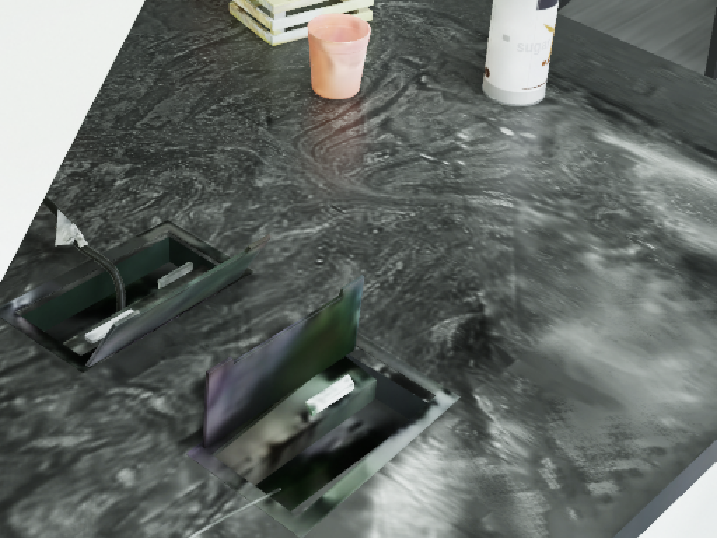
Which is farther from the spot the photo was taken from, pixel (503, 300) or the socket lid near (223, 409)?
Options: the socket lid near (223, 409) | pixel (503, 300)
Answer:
pixel (503, 300)
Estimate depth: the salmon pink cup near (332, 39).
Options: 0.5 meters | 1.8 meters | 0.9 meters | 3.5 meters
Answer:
1.8 meters
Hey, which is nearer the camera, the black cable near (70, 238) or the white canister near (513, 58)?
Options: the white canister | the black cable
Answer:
the black cable
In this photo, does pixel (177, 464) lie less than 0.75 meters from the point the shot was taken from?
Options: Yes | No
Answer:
No
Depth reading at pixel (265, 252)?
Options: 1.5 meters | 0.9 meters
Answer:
1.5 meters
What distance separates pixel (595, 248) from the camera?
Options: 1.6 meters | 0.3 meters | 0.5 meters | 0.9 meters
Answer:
1.6 meters
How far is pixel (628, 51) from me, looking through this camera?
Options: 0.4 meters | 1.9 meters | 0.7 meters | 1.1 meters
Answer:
1.9 meters
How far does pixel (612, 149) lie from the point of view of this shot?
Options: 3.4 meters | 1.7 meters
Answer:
1.7 meters
